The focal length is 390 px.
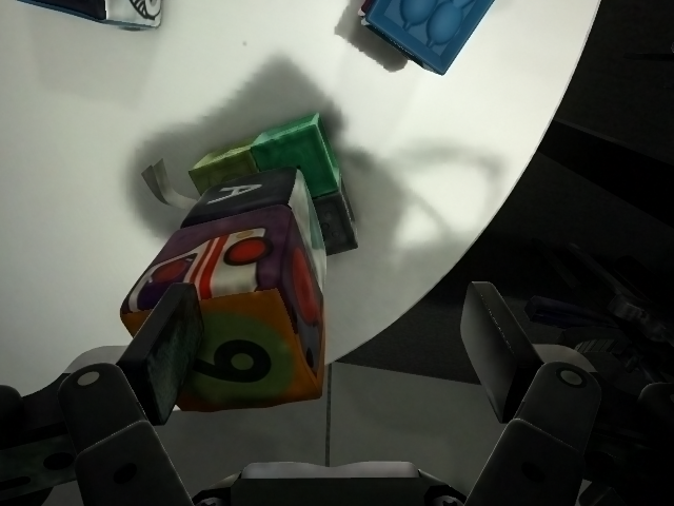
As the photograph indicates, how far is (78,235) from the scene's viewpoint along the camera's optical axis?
392mm

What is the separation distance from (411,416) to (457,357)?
11.60 inches

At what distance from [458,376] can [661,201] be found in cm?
116.5

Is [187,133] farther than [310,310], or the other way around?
[187,133]

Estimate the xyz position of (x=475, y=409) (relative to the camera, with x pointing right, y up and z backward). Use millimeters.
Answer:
(494, -558, -1385)

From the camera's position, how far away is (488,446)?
4.129 feet

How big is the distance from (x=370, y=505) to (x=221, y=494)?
25 millimetres

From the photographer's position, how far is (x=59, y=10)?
23.4cm

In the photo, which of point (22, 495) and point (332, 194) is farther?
point (332, 194)

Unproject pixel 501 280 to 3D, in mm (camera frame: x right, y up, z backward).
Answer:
(545, -92, -1282)

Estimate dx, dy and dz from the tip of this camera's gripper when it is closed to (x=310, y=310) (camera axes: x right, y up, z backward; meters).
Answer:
(-0.013, -0.019, -0.070)

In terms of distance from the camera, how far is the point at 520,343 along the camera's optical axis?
3.69 inches

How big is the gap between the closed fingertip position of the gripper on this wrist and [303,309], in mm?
63

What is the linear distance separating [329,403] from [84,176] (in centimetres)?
109.6

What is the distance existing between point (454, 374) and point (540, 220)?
66.3cm

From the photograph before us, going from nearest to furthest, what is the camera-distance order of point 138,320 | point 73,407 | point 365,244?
point 73,407
point 138,320
point 365,244

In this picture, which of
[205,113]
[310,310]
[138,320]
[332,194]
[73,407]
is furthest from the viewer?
[205,113]

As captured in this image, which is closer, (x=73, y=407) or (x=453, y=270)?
(x=73, y=407)

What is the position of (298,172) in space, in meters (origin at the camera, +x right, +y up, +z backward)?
(-0.028, 0.059, -0.284)

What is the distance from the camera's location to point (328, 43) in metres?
0.308

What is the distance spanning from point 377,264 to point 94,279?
0.998 ft

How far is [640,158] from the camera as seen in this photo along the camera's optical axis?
0.500 meters

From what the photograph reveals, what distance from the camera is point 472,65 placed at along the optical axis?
315mm

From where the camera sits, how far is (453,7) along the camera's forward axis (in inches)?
8.11

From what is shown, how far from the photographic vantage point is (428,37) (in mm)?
214

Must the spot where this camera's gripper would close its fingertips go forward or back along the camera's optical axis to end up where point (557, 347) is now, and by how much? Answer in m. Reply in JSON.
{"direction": "back", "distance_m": 0.041}

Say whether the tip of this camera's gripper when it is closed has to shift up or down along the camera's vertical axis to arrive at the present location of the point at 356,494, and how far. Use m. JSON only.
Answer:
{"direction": "down", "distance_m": 0.027}
